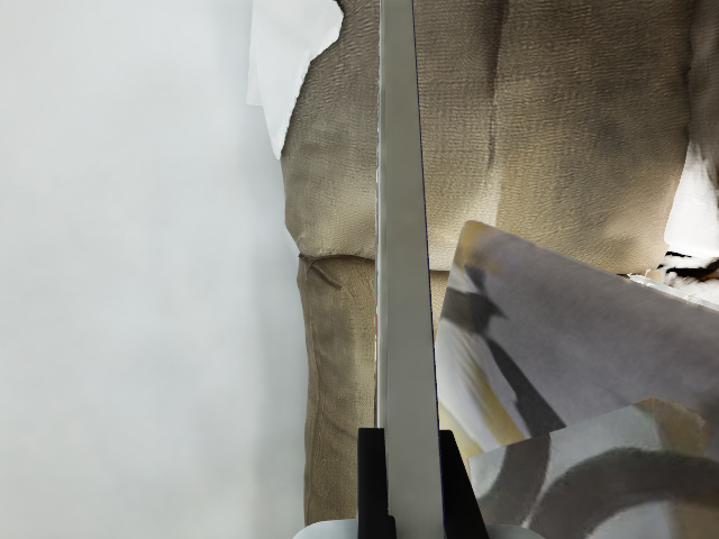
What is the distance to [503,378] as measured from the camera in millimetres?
249

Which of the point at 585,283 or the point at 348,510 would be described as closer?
the point at 585,283

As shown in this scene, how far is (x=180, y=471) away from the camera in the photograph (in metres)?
0.81

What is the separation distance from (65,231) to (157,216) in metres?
0.14

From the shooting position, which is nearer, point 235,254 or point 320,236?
point 320,236

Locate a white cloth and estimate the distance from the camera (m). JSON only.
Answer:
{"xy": [279, 48], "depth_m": 0.546}

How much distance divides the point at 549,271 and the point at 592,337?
5.9cm

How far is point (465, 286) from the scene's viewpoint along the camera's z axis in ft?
1.05

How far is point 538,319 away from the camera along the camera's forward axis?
0.25 meters

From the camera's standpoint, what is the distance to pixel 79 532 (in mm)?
792

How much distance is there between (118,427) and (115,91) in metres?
0.55

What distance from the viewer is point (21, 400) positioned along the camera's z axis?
0.74 metres

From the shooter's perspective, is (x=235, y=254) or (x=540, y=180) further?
(x=235, y=254)

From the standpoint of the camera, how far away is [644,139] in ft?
1.48

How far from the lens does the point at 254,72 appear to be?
0.65 metres

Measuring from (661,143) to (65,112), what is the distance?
0.79 m

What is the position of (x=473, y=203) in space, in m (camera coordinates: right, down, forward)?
(0.127, -0.073, 0.511)

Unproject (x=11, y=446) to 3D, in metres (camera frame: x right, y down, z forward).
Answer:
(-0.570, 0.290, 0.751)
